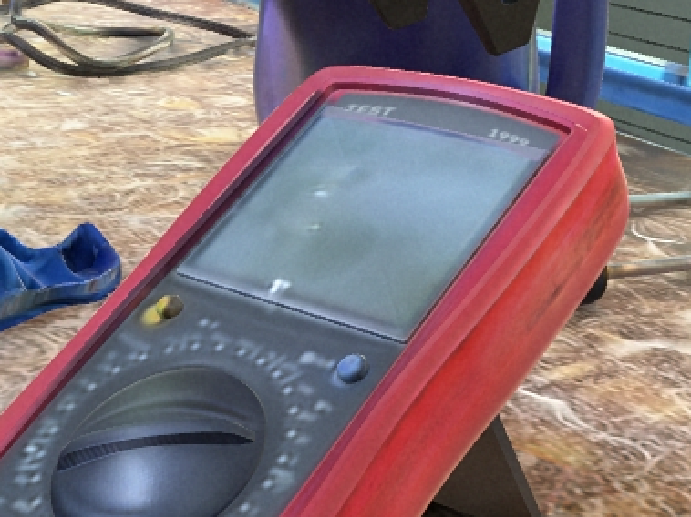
- Which is closest to the camera between the spot at (622, 516) and the spot at (261, 379)?
= spot at (261, 379)
- From the spot at (609, 177), how far is the spot at (622, 516)? Measure in centimeters.
= 10.7
- farther from camera: the spot at (301, 503) or the spot at (655, 423)?
= spot at (655, 423)
- Between the spot at (301, 503) and the spot at (75, 496), how far is it? Measure in centimeters.
= 4.5
- Estimate the distance that separates the spot at (655, 423) and the spot at (97, 472). Measure in centimeters.
= 20.4
- How far away does the spot at (609, 177) sit from the point where this was shot? Measure in centimeters.
= 28.7
- what is distance of the spot at (97, 472) to the camera
Measure in centimeters.
= 25.7
- Guess how far the spot at (75, 496) is from the lens. Measure in centimeters.
= 25.7
